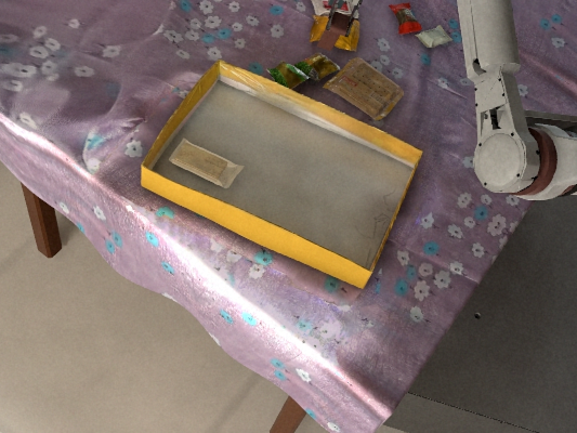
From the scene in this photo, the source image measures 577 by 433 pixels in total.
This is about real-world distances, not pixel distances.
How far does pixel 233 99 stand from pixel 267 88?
53 mm

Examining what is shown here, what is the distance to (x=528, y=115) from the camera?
0.760 metres

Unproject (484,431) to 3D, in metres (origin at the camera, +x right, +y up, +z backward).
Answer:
(0.351, -0.385, -1.354)

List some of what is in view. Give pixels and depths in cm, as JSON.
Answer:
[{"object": "brown cracker packet", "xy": [387, 93], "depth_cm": 111.6}, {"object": "beige wafer packet", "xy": [192, 159], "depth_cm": 98.7}, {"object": "small white packet", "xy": [440, 38], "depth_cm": 120.3}, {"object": "yellow tray box", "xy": [339, 213], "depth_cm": 99.6}, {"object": "red brown candy packet", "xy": [409, 21], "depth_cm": 120.5}, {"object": "green gold snack pouch", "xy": [322, 63], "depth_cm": 111.9}]

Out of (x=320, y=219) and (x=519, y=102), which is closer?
(x=519, y=102)

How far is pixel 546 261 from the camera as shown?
4.862 feet

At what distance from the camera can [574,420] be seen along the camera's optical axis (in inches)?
52.02

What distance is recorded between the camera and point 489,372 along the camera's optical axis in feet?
4.397

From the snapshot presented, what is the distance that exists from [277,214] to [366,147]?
0.182 metres

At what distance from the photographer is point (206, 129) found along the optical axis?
3.399ft

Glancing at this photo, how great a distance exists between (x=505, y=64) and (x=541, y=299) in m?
0.808

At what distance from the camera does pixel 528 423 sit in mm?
1304

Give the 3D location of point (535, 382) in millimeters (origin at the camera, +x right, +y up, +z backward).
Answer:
(439, -295, -1346)

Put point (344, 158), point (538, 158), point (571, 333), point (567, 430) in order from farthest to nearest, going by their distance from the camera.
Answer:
point (571, 333)
point (567, 430)
point (344, 158)
point (538, 158)

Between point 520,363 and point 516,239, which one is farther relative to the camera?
point 516,239

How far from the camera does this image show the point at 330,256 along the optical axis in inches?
35.99

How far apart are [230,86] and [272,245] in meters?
0.276

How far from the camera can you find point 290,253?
0.941 metres
